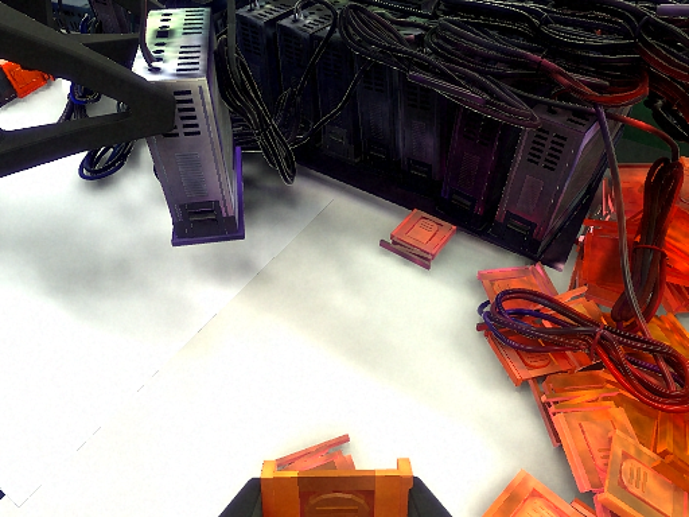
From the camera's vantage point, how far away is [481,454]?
19.7 cm

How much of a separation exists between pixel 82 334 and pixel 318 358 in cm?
11.8

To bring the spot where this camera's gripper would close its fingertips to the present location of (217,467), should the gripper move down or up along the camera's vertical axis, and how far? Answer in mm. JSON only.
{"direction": "down", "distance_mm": 34}

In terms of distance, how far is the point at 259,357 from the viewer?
9.02 inches

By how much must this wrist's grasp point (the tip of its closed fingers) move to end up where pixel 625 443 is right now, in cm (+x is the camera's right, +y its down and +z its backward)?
(10.6, 1.8, -7.8)

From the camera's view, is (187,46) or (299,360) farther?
(299,360)

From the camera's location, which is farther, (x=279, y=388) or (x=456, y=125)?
(x=456, y=125)

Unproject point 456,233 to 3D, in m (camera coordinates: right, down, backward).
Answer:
(0.067, -0.015, -0.287)

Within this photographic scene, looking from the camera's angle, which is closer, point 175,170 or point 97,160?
point 175,170

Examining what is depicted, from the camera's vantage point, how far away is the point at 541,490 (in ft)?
0.591

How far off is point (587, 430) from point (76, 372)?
22.3 cm

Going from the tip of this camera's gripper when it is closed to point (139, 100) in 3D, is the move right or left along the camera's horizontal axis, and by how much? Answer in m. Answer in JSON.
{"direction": "left", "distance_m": 0.071}

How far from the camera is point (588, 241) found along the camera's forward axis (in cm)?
25.6

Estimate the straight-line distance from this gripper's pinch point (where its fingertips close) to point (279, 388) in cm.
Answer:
12.2

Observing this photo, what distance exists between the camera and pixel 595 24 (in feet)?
0.701

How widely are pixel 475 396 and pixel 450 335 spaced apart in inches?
1.30

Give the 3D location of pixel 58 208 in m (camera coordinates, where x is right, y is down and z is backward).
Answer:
(-0.181, -0.032, -0.304)

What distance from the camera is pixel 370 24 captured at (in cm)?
24.1

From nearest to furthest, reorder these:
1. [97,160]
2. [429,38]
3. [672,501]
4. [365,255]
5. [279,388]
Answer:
[672,501], [279,388], [429,38], [365,255], [97,160]

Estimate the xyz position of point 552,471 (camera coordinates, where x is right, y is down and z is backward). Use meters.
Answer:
(0.083, 0.086, -0.193)

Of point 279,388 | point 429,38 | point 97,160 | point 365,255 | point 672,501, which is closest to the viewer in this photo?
point 672,501

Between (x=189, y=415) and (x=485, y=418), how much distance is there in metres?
0.129

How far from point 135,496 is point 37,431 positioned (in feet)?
0.183

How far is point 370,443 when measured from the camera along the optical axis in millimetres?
201

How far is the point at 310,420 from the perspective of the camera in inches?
8.17

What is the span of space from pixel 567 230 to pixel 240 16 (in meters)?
0.241

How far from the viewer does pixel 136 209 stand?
302mm
